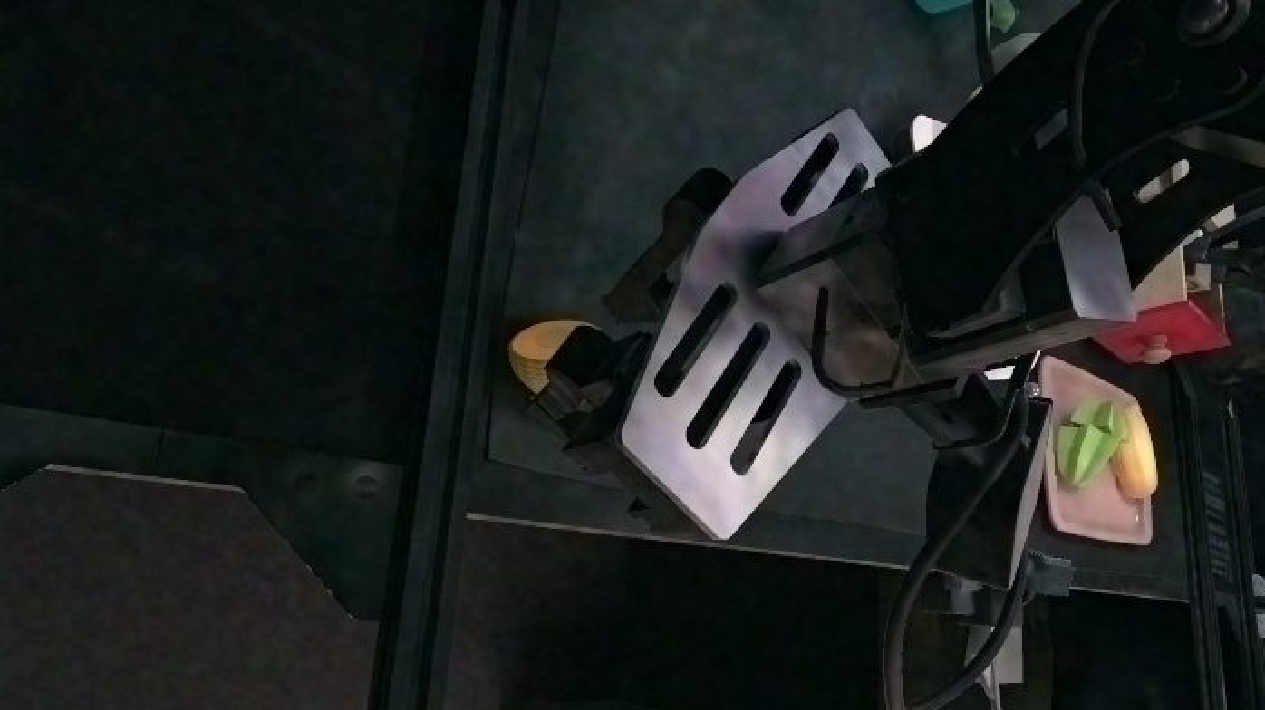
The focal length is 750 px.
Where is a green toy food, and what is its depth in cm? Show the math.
Position in the image: (1079, 459)
Opposite edges: (1072, 485), (1093, 425)
Span in pixels = √((1093 − 1072)² + (485 − 425)²) = 64 px
Actual span ≈ 5.2 cm
Distance = focal length × actual span ÷ span in pixels = 750 × 5.2 ÷ 64 = 60.9 cm
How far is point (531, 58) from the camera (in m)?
0.35
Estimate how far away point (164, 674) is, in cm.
82.9
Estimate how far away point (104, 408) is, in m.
0.23
